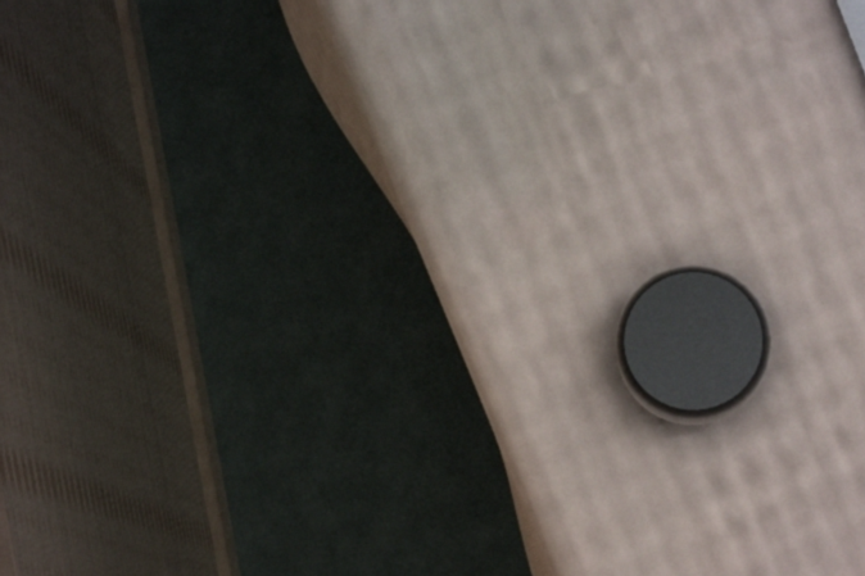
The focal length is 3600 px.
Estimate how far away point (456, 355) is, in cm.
157.9
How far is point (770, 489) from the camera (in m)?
0.85
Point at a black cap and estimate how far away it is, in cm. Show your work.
Position in the image: (670, 364)
Opposite edges: (693, 264), (693, 424)
Apparent size = 424 − 264 = 160 px
True size ≈ 3.7 cm
Distance from the camera = focal length × true size / apparent size = 3600 × 3.7 / 160 = 83.2 cm
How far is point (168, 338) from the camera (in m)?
1.49
